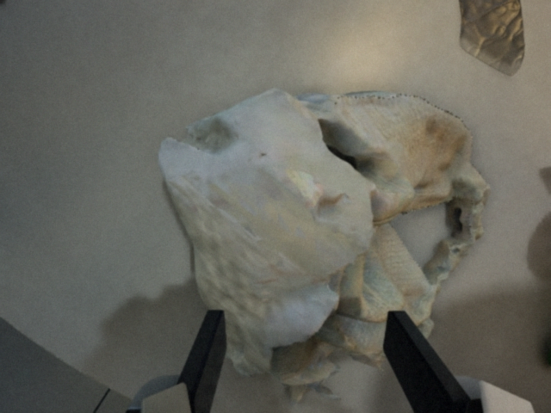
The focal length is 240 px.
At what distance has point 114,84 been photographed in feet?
0.53

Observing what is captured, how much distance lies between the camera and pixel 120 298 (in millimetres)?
205

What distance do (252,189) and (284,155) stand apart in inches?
0.77

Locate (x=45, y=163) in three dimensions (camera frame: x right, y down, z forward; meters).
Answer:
(-0.168, -0.031, 0.175)

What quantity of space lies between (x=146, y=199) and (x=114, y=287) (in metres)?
0.09

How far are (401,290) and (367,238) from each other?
0.10 meters

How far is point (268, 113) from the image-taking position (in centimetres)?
10.6

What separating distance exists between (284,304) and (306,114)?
0.09m

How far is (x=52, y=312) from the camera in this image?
8.16 inches

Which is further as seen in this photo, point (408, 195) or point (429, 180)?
point (429, 180)

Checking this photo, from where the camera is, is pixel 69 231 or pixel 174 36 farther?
pixel 69 231

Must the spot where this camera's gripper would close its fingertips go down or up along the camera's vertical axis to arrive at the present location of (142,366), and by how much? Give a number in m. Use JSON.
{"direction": "down", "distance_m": 0.098}

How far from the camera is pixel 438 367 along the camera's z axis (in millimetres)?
76

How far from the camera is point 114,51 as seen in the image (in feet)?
0.52

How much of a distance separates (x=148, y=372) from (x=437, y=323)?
271mm

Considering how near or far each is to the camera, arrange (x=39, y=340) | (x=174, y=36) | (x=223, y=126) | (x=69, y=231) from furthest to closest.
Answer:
(x=39, y=340)
(x=69, y=231)
(x=174, y=36)
(x=223, y=126)

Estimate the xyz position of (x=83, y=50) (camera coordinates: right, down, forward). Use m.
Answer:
(-0.126, -0.102, 0.157)

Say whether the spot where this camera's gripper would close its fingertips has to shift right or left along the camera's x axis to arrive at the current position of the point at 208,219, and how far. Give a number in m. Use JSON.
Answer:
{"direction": "left", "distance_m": 0.044}

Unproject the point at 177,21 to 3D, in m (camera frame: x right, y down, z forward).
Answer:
(-0.063, -0.119, 0.154)

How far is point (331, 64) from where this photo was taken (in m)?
0.16

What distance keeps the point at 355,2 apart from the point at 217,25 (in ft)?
0.29

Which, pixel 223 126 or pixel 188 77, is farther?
pixel 188 77

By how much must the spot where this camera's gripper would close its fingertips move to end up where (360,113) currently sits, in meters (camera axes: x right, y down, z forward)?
(0.030, -0.099, 0.007)

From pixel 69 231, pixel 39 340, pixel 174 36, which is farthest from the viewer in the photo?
pixel 39 340

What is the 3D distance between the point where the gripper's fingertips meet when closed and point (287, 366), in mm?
87

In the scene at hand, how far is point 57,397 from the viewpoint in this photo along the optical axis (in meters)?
0.48

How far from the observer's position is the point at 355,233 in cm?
9.3
